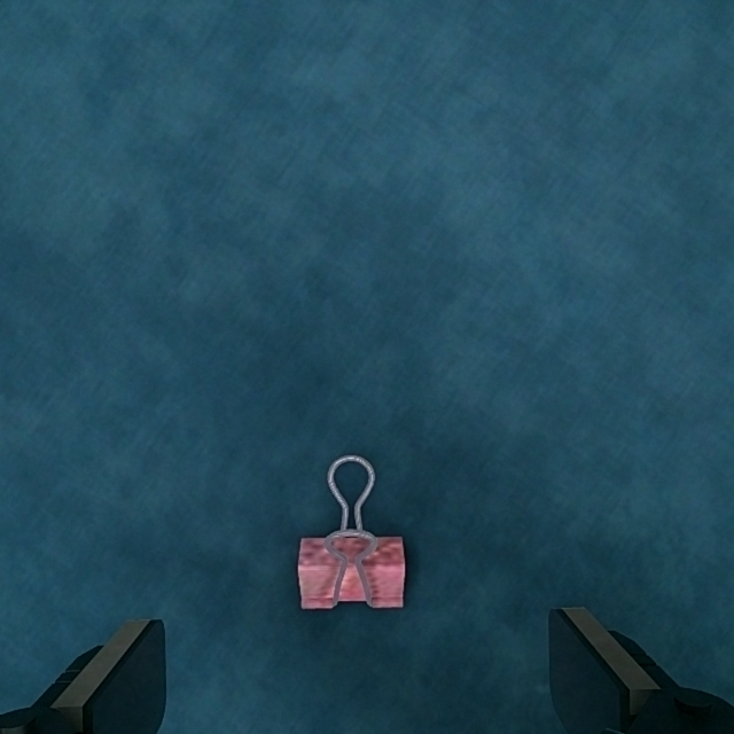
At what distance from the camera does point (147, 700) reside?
0.411ft

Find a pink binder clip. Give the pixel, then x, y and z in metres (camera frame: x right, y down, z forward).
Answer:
[338,562], at (-0.008, 0.057, 0.189)

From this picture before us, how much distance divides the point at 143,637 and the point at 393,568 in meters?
0.081

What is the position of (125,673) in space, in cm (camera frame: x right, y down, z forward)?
(-4.3, 5.4, 11.4)

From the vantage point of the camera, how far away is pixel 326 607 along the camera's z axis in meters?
0.197

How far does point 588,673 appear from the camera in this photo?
11.5cm

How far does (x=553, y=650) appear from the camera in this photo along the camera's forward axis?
0.445ft

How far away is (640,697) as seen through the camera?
101mm

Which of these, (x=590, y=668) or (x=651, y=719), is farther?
(x=590, y=668)

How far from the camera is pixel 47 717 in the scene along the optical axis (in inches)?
3.75

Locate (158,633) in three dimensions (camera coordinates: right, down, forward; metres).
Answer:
(-0.043, 0.055, 0.133)

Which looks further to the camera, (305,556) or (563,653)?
(305,556)

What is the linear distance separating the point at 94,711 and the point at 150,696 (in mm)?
29

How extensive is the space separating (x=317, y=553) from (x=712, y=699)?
0.117 meters

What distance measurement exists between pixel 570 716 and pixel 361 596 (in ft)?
0.275

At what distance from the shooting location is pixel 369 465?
0.199 meters

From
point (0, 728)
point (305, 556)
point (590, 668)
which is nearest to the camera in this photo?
point (0, 728)

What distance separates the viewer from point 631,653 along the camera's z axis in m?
0.122
